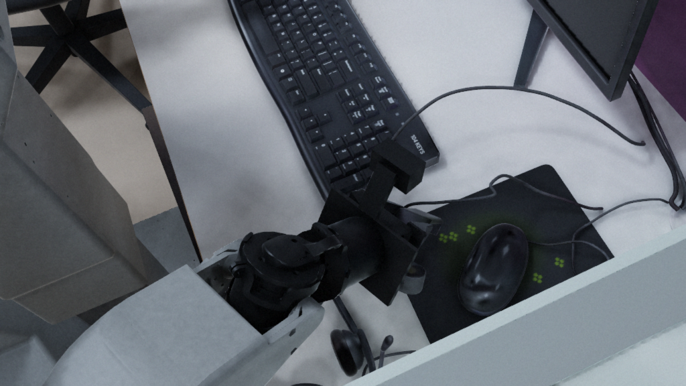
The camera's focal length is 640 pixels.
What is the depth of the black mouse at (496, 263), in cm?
71.3
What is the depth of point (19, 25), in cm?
212.0
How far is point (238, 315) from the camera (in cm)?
44.2
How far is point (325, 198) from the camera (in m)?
0.757
